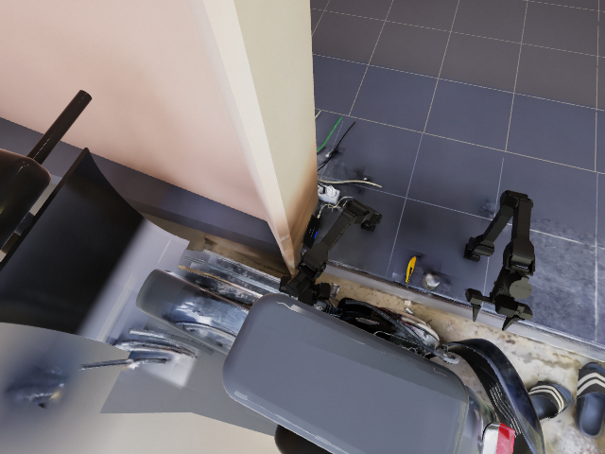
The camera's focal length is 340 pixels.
Please tell me the depth of the spot at pixel (526, 82) as seen from the camera. In meters, please. -> About 1.89 m.
How far off is the black striped slipper near (591, 413) from whoever took this picture, in meters? -> About 1.35 m.
Between the spot at pixel (459, 231) and the spot at pixel (85, 314), which is nearer the lens? -> The spot at pixel (85, 314).
Seen from the camera, which is farther off, the spot at pixel (346, 359) or the spot at pixel (145, 182)? -> The spot at pixel (145, 182).
Depth-wise, the spot at pixel (356, 315) or the spot at pixel (558, 127): which comes first? -> The spot at pixel (356, 315).
